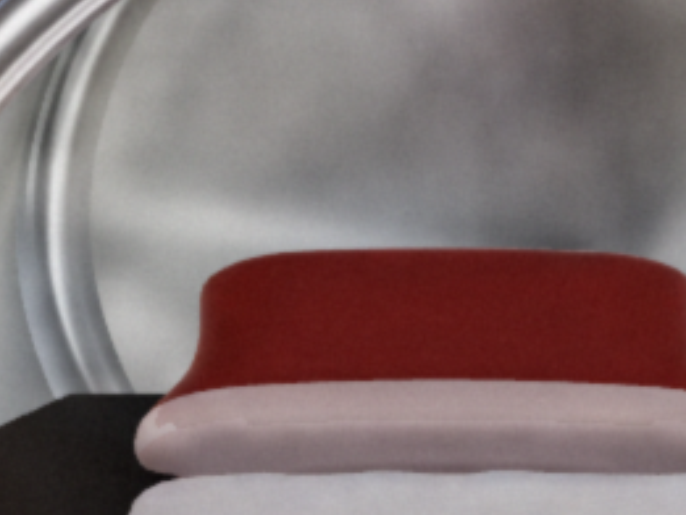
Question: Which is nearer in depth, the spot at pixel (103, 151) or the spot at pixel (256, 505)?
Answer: the spot at pixel (256, 505)

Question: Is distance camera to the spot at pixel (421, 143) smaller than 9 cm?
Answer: nope

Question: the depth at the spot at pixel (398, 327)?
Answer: about 7.7 cm

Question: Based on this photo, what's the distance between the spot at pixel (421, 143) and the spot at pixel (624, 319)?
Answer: about 4.8 cm

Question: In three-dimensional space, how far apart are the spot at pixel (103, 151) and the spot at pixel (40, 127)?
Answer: about 0.5 cm

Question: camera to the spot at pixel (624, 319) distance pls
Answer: about 7.6 cm

